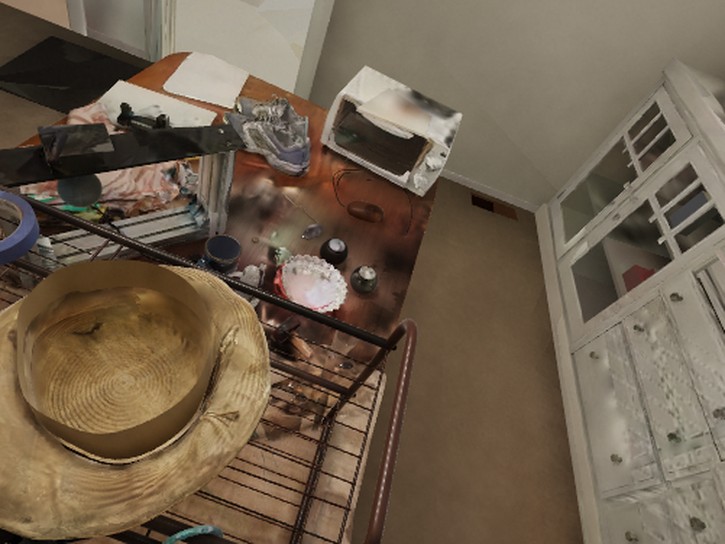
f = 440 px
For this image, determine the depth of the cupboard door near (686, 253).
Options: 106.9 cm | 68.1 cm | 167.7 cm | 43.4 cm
167.7 cm
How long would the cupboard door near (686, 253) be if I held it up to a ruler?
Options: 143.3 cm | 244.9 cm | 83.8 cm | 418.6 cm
83.8 cm
